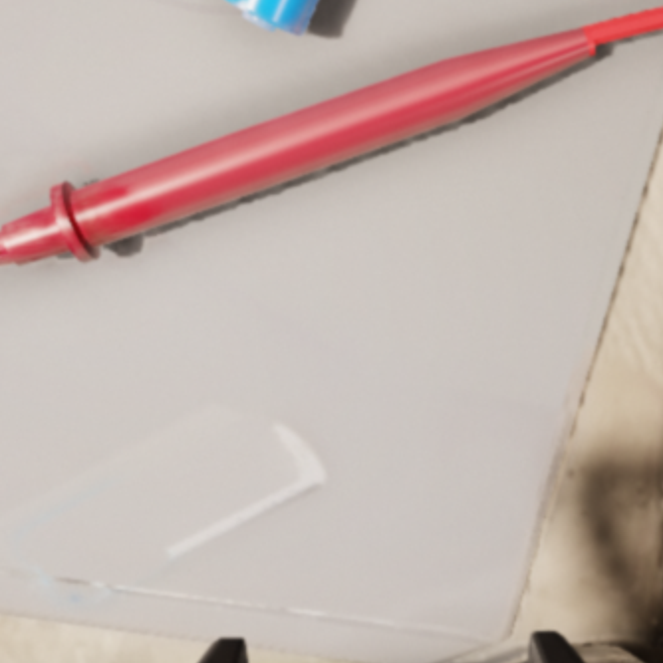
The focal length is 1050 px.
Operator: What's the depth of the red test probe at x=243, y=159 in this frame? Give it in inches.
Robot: 6.6 inches.
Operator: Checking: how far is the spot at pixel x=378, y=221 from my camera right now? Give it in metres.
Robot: 0.183 metres.
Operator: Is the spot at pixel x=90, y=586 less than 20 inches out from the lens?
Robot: Yes.
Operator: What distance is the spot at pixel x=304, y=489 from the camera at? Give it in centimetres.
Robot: 19.9 centimetres.
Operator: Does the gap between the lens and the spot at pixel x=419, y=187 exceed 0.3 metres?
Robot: No.
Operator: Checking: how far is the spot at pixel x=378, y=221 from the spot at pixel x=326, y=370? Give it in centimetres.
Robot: 2.9 centimetres.
